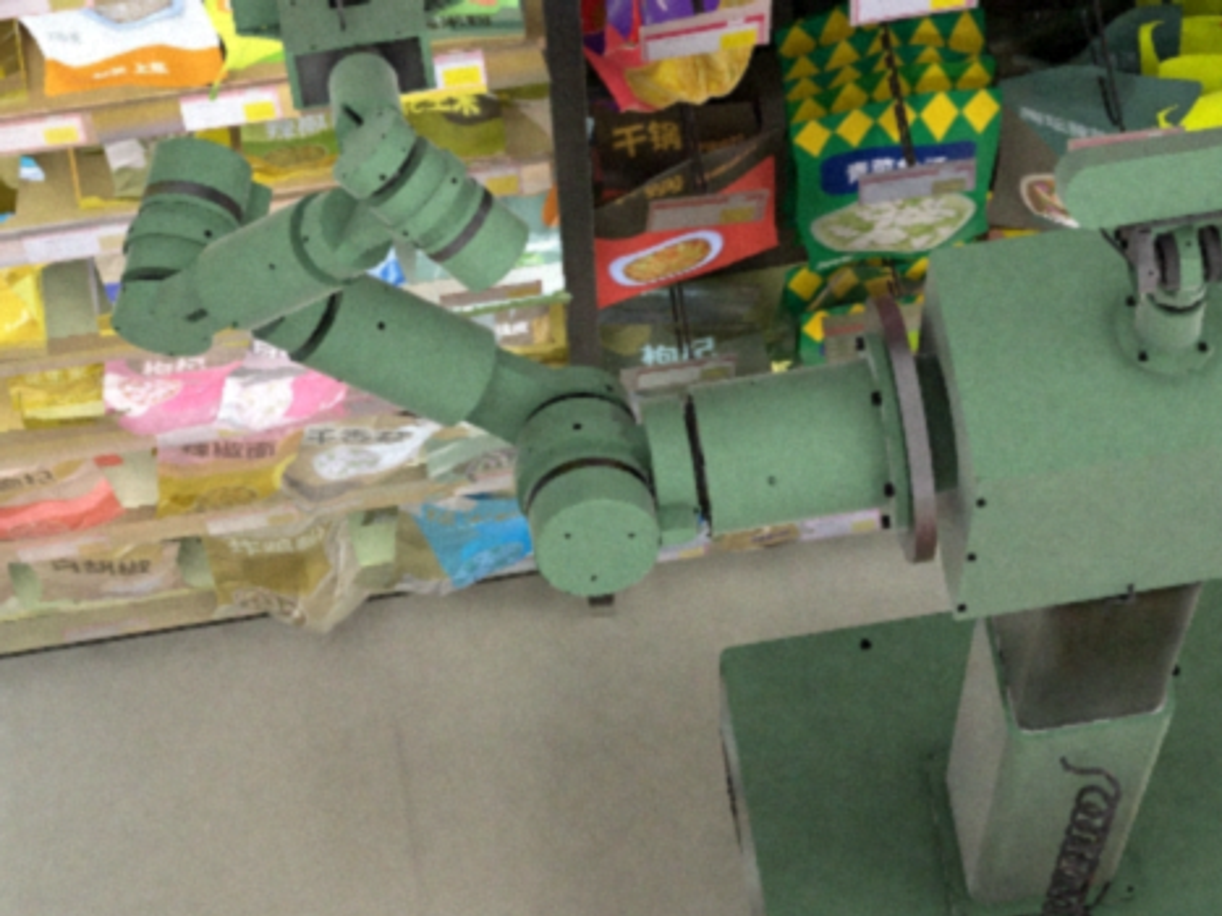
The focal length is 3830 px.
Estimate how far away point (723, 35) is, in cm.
293.3
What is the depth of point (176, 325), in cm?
253.1
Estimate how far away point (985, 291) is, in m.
2.627
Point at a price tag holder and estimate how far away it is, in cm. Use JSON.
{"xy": [744, 30], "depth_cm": 293.3}
